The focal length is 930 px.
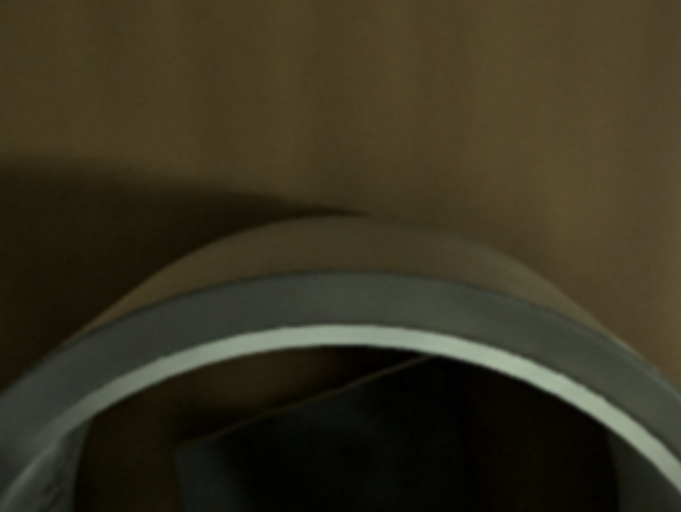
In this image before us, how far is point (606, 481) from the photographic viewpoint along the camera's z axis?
0.416 ft

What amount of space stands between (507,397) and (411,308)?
0.055m

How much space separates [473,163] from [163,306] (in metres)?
0.057

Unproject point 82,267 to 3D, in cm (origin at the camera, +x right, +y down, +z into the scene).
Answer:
(-3.4, 0.2, 12.4)

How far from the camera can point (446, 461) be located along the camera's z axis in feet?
0.405

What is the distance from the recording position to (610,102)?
11.9 centimetres

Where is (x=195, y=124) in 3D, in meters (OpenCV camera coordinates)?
(-0.018, -0.016, 0.121)

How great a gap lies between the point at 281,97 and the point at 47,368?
0.181 ft

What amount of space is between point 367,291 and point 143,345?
19 mm

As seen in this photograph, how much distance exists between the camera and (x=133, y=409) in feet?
0.415

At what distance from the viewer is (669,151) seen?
120mm

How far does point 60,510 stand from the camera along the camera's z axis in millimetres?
121

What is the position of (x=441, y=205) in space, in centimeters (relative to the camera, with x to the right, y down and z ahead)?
(1.3, -0.6, 12.2)

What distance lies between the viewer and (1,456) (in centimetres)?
7.7

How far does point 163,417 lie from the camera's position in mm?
126

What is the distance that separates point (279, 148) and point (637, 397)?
6.1 cm

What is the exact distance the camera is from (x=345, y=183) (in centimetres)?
12.2
